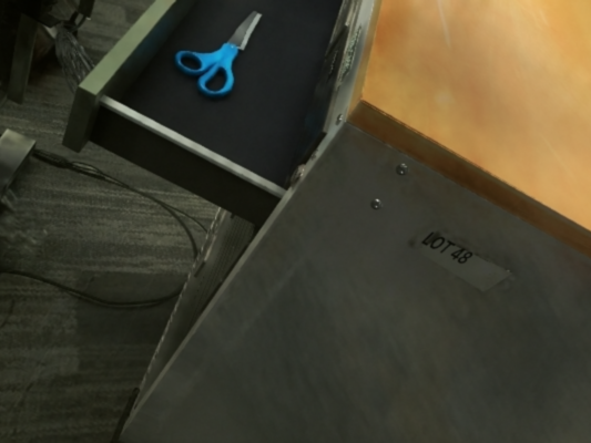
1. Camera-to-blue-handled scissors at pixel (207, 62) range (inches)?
27.5 inches.
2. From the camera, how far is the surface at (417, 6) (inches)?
22.1 inches.
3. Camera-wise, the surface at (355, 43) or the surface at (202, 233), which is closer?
The surface at (355, 43).
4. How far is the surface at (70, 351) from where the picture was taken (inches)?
43.7 inches.
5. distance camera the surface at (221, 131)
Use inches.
25.4 inches.
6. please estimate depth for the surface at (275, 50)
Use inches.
31.6 inches.
